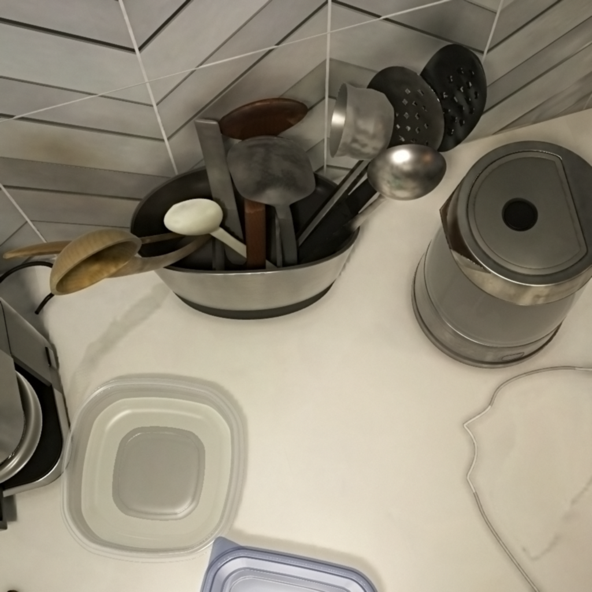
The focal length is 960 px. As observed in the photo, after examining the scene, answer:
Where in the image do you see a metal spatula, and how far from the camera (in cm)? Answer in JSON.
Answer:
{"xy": [267, 167], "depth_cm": 86.1}

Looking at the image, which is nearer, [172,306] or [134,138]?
[134,138]

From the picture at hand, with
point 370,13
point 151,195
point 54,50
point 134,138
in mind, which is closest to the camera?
point 54,50

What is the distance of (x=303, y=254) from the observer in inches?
37.85

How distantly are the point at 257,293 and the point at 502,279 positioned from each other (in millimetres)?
248

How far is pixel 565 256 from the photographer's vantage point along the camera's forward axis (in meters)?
0.772

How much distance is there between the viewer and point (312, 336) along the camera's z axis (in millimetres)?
998

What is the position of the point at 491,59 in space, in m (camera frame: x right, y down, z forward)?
(0.180, -0.218, 0.889)

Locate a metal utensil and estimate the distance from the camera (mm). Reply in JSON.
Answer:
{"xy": [358, 139], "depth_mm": 771}

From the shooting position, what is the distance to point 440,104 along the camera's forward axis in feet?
2.513

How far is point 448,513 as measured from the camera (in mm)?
944

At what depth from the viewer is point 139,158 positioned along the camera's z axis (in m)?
0.873

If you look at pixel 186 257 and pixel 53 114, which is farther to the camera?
pixel 186 257

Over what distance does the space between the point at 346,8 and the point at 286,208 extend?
21.2 centimetres

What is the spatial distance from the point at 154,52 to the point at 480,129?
0.438 meters

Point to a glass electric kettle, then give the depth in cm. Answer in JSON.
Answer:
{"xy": [513, 258], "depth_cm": 77.2}

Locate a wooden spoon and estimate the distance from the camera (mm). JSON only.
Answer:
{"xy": [118, 250], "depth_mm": 734}

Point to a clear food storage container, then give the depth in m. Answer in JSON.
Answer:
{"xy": [177, 451], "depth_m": 0.964}

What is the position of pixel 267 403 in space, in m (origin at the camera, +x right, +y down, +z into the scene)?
(-0.029, 0.109, 0.979)

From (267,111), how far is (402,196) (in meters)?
0.134

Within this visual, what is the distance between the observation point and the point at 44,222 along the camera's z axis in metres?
0.942

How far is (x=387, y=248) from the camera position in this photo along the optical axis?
102.5cm

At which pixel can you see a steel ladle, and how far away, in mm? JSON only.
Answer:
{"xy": [418, 179], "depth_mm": 789}
